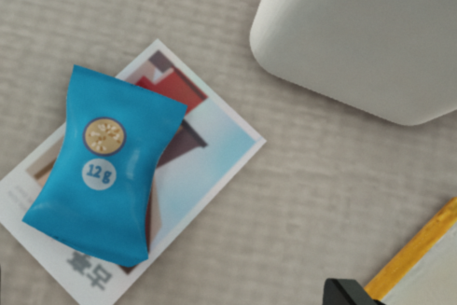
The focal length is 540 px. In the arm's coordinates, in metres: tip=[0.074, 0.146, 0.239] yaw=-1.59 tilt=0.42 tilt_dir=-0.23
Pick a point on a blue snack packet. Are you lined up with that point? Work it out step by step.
Blue snack packet: pixel (87, 191)
Where the gripper would land: (130, 286)
Error right in the image ≈ -0.028 m
Error up in the image ≈ 0.047 m
Image right, in the arm's axes = (cos(yaw), sin(yaw)) = (cos(-1.59), sin(-1.59)) = (-0.019, -1.000)
Image up, in the arm's axes = (-sin(yaw), cos(yaw)) = (1.000, -0.019)
Move = error right × image right + error up × image up = -0.028 × (-0.019, -1.000) + 0.047 × (1.000, -0.019) = (0.048, 0.027) m
Target = tip + move = (0.074, 0.146) + (0.048, 0.027) = (0.122, 0.173) m
Distance to move = √(0.048² + 0.027²) = 0.055 m
Lined up (within 0.02 m)? 0.055 ≥ 0.02, so no
